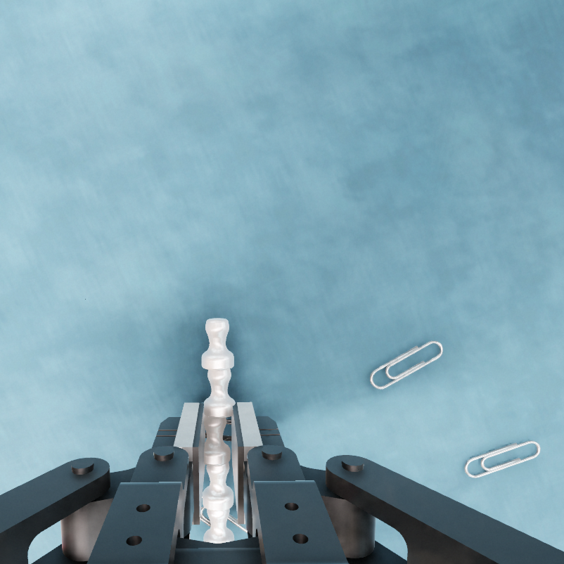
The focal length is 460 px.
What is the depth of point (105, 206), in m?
0.161
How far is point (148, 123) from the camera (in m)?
0.157
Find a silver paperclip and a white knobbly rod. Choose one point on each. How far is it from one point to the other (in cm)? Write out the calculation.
Silver paperclip: at (394, 362), depth ≈ 16.5 cm
White knobbly rod: at (219, 470), depth ≈ 15.1 cm
Gap across the image ≈ 7.1 cm
Depth gap = 16.5 - 15.1 = 1.4 cm
Distance = sqrt(gap across the image^2 + depth gap^2) = sqrt(7.1^2 + 1.4^2) = 7.2 cm
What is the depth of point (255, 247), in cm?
16.2
